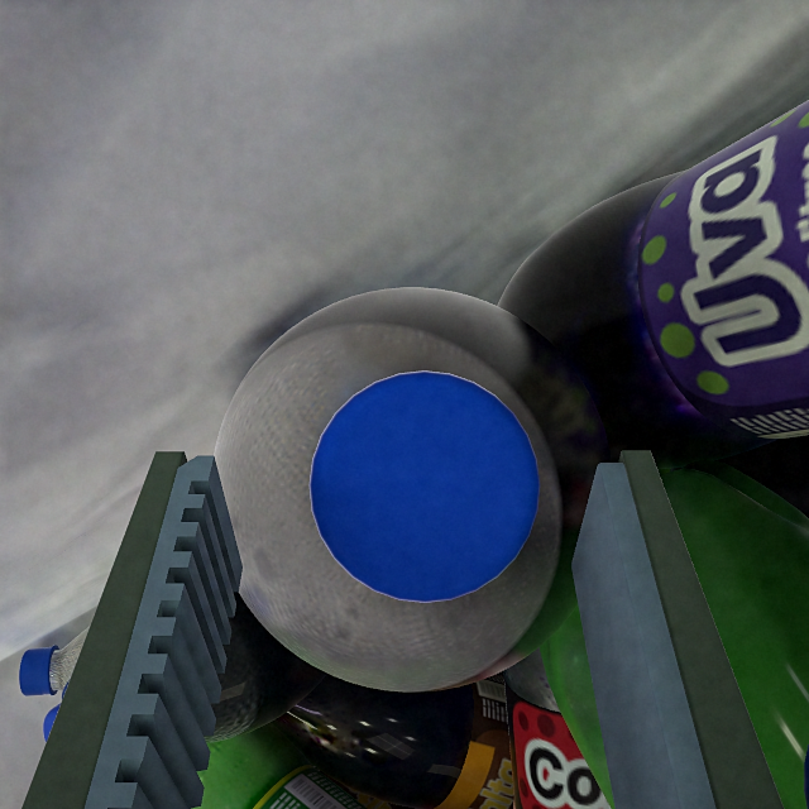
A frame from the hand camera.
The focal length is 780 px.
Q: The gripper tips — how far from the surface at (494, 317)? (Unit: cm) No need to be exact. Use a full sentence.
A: The surface at (494, 317) lies roughly 7 centimetres from the fingertips.
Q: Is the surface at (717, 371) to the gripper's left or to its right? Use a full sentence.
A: From the hand's current position, the surface at (717, 371) is to the right.
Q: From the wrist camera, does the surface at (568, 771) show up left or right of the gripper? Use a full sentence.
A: To line up with the surface at (568, 771), the gripper must shift right.
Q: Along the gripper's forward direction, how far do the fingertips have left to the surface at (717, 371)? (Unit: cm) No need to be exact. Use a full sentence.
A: Moving straight along its axis, the tool tip reaches the level of the surface at (717, 371) after 9 centimetres.
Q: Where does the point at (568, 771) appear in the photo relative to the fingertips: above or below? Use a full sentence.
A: In the photo, the point at (568, 771) is below the fingertips.
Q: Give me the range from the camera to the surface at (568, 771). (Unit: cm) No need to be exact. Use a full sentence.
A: The distance between the lens and the surface at (568, 771) is 36 centimetres.
